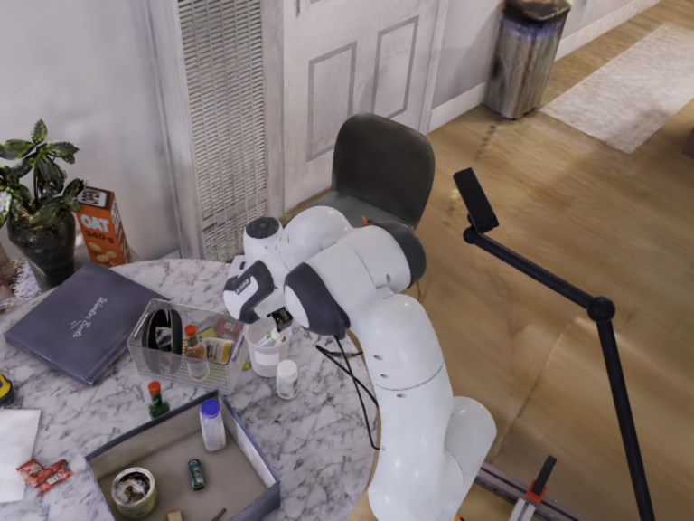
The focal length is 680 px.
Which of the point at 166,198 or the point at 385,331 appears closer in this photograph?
the point at 385,331

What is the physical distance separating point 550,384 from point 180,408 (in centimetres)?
165.6

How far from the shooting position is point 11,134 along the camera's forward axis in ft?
6.796

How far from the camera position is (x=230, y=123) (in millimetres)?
2499

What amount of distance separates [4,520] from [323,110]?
2.164m

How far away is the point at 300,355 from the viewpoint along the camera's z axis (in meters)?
1.757

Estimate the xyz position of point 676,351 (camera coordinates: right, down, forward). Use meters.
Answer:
(1.366, 0.377, 2.820)

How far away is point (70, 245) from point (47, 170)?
264 millimetres

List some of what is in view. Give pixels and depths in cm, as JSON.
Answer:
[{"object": "green can", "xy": [138, 506], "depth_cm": 139.2}, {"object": "dark box lid", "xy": [70, 331], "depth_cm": 173.3}, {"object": "pill bottle", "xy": [284, 387], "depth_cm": 162.4}, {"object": "potted plant", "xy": [48, 241], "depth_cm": 188.5}, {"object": "flat sachet", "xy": [52, 479], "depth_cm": 147.0}]

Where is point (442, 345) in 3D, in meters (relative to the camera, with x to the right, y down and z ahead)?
(0.388, 0.344, 2.771)

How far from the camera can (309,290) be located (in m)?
0.926

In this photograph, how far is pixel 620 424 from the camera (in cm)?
130.3

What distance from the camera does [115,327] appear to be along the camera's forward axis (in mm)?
1757

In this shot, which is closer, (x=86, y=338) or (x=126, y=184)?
(x=86, y=338)

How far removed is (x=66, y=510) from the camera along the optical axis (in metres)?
1.431

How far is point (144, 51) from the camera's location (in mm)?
2252

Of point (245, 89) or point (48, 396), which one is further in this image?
point (245, 89)

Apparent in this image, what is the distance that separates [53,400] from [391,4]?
223.7cm
